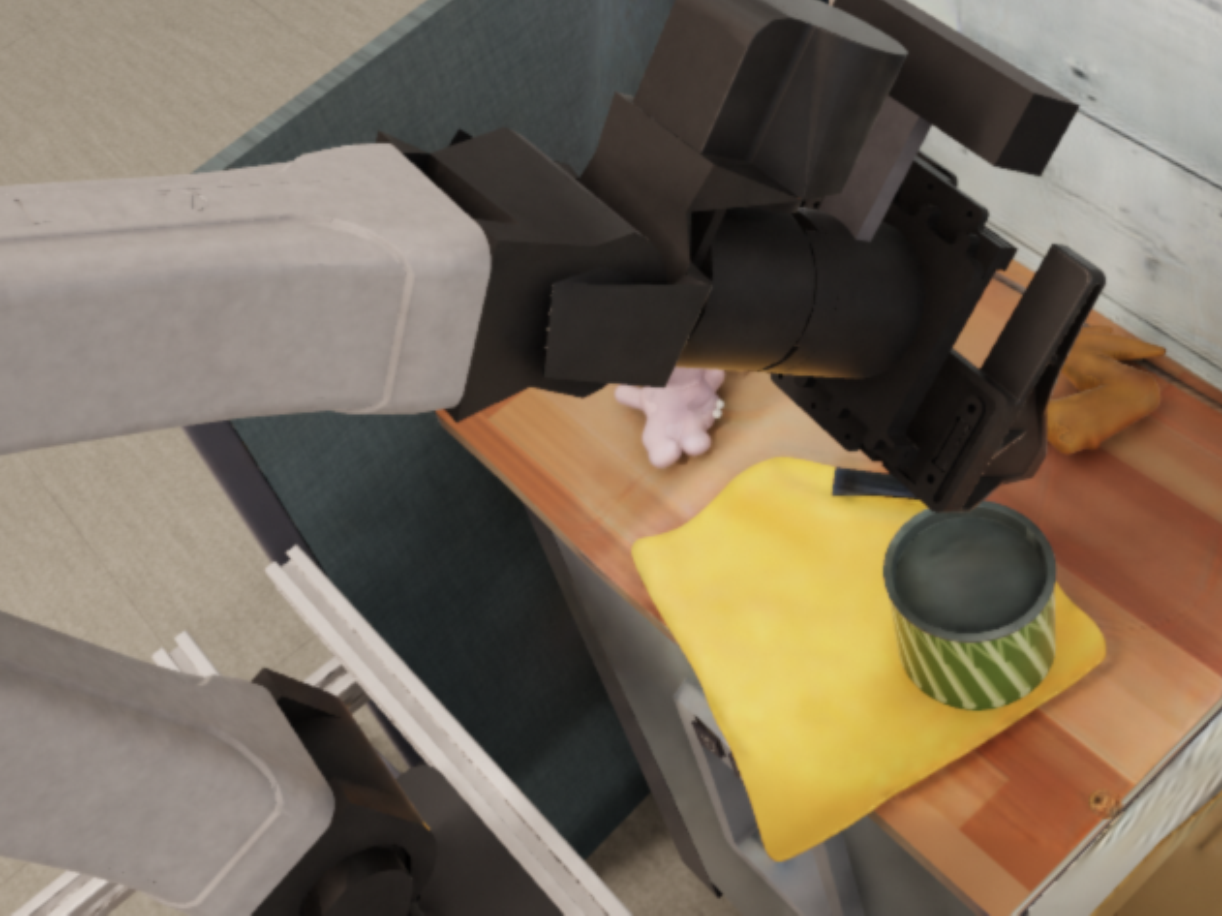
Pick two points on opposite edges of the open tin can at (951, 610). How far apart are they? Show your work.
True span ≈ 6.4 cm
Opposite edges: (892, 620), (1055, 594)
Span in pixels = √((1055 − 892)² + (620 − 594)²) = 165 px
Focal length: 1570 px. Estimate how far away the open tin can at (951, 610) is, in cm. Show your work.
Depth = focal length × true span ÷ span in pixels = 1570 × 6.4 ÷ 165 = 60.9 cm
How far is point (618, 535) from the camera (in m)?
0.749
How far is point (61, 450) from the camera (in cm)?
166.2
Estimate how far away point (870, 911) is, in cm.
81.6
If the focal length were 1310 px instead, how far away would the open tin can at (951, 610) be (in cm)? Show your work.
Depth = focal length × true span ÷ span in pixels = 1310 × 6.4 ÷ 165 = 50.8 cm
